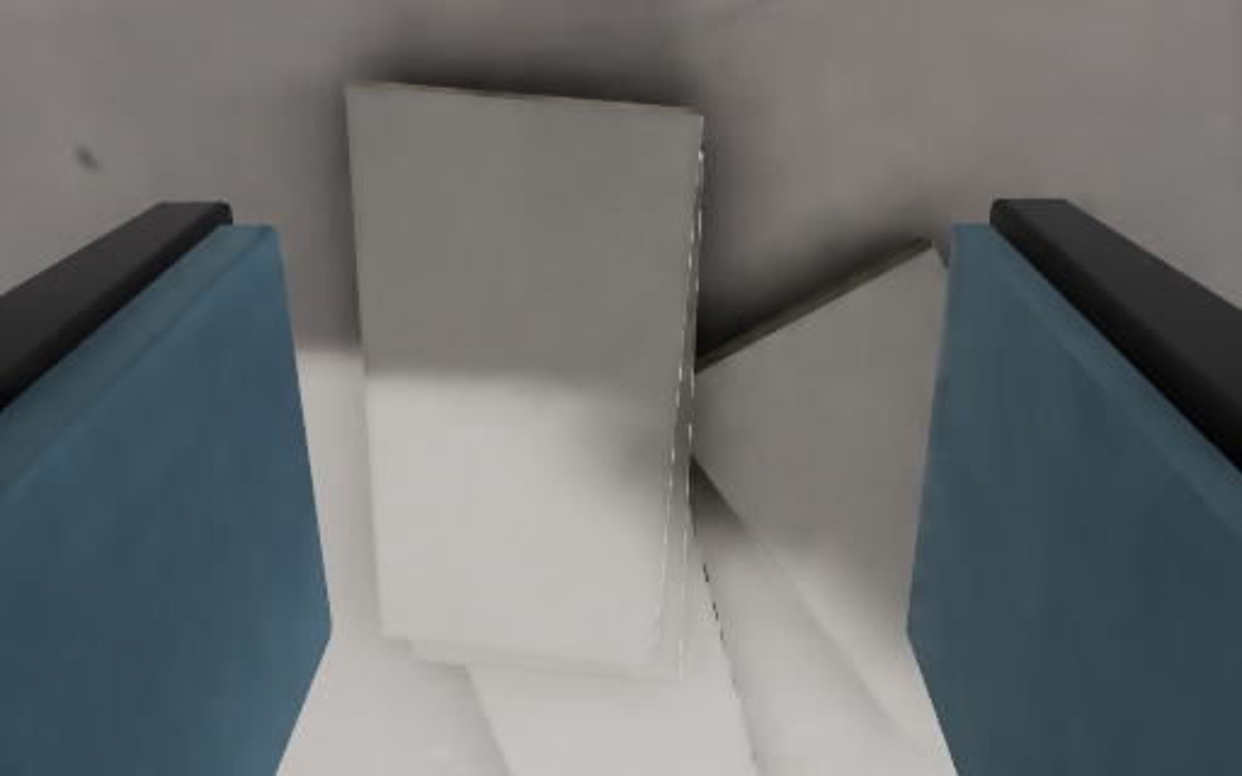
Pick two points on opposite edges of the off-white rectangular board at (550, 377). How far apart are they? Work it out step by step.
Physical span: about 3.6 cm
Edges: (364, 362), (679, 389)
Span in pixels = sqrt((679 - 364)^2 + (389 - 362)^2) = 316 px
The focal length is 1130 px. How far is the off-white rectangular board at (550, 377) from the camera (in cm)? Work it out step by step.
Distance = focal length * physical span / span in pixels = 1130 * 3.6 / 316 = 12.9 cm
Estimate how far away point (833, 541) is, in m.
0.142
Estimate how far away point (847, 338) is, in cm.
12.7
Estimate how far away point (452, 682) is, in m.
0.165
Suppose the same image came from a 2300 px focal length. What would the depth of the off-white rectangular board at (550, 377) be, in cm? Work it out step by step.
Distance = focal length * physical span / span in pixels = 2300 * 3.6 / 316 = 26.2 cm
